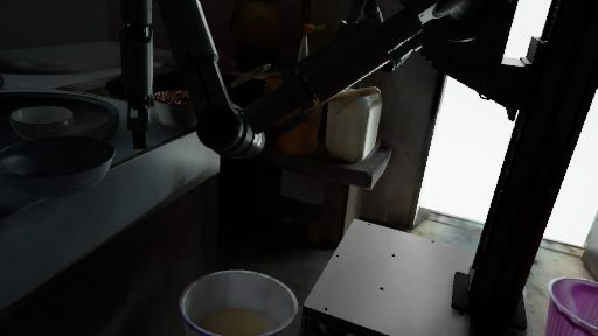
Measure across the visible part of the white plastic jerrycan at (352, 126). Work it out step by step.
Physical size: about 27.7 cm
Edges: (350, 160), (355, 99)
Size in the image = sqrt((355 - 350)^2 + (160 - 99)^2) = 61 px
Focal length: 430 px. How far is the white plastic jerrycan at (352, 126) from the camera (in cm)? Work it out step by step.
Depth = focal length * physical size / size in the image = 430 * 27.7 / 61 = 195.3 cm
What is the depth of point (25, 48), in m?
2.182
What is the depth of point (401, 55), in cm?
162.1
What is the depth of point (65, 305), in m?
0.917
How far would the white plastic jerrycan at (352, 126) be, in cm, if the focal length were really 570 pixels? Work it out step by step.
Depth = focal length * physical size / size in the image = 570 * 27.7 / 61 = 258.8 cm
